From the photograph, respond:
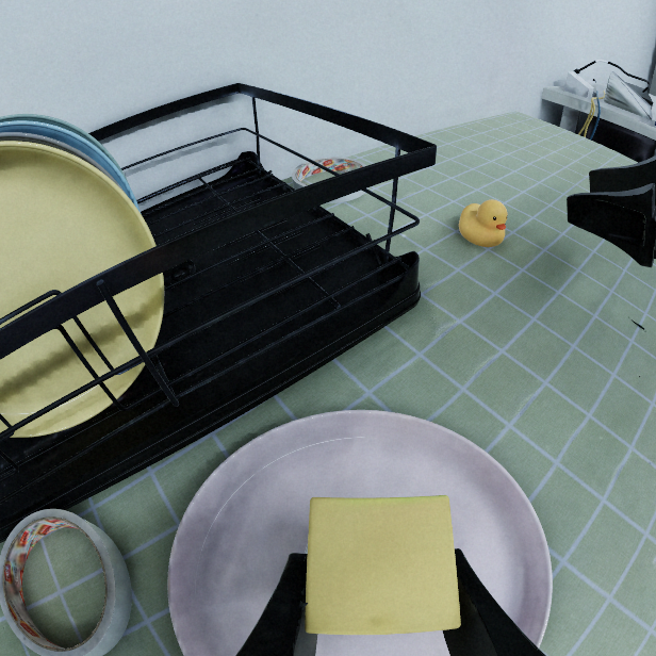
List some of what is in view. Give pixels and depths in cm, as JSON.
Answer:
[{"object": "yellow rubber duck", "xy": [475, 226], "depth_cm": 33.7}, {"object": "yellow cube", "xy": [354, 568], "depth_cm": 7.7}, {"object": "black dish rack", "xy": [232, 236], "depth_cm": 16.6}]

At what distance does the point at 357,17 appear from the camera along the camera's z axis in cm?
39.5

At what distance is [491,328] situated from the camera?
27.6 cm

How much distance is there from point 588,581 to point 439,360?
6.87 inches

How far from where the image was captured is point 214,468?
8.57 inches

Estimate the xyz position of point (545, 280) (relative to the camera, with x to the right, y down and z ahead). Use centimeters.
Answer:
(19.2, -4.0, 30.8)

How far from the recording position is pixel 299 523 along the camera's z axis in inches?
7.45

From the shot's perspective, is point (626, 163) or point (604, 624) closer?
point (604, 624)

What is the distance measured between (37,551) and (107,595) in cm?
7.4

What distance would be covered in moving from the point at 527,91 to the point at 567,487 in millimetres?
858

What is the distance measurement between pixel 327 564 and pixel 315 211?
13.35 inches

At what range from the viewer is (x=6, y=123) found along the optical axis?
0.147 metres

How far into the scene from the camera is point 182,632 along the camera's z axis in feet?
0.449

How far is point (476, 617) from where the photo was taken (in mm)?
66

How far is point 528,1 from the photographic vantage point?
51.3 cm

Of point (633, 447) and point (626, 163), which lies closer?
point (633, 447)

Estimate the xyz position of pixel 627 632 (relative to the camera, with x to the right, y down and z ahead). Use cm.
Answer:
(15.5, 17.0, 12.1)

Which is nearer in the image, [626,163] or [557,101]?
[626,163]
